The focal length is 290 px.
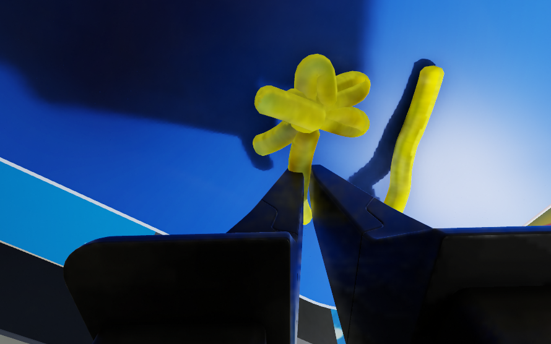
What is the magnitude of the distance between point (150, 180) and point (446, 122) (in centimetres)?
13.3

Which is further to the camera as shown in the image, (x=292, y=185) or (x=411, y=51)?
(x=411, y=51)

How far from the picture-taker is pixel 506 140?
4.96 inches

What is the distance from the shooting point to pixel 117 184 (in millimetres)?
135

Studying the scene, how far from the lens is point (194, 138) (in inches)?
4.91

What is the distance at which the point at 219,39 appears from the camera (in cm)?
10.6

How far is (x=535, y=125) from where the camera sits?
0.123 m

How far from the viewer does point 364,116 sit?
0.092 meters

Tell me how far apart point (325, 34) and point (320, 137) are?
0.041 m

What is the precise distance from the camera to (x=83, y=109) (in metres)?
0.118

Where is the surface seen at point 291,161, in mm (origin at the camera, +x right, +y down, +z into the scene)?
(5, -4, 97)

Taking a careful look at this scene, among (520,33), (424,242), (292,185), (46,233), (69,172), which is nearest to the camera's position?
(424,242)

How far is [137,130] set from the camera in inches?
4.84

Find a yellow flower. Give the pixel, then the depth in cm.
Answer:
[314,110], 7.7 cm

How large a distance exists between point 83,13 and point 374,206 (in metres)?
0.116

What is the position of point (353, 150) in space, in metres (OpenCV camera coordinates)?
(0.034, -0.010, 0.128)

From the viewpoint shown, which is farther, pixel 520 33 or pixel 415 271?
pixel 520 33
